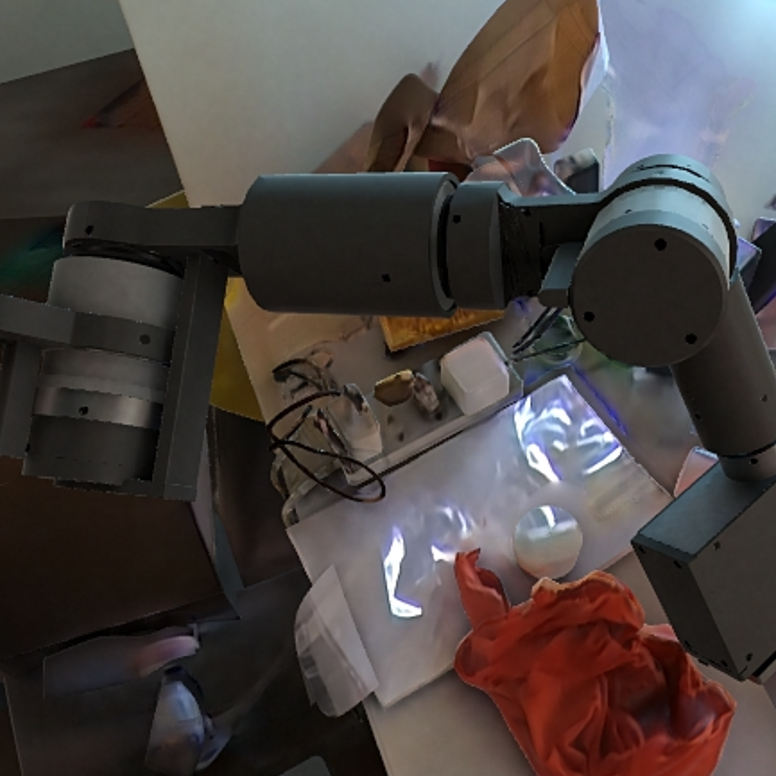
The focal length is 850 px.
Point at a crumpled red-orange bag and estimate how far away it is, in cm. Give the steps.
Location: (624, 676)
Endpoints: (457, 648), (731, 720)
Apparent size = √((731 - 457)² + (720 - 648)²) = 283 px
True size ≈ 17.6 cm
Distance = focal length × true size / apparent size = 850 × 17.6 / 283 = 52.9 cm
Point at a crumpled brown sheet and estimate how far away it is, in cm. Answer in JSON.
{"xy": [517, 79], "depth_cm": 76.0}
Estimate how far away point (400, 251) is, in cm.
36.8
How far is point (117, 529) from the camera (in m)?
1.14
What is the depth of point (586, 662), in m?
0.53
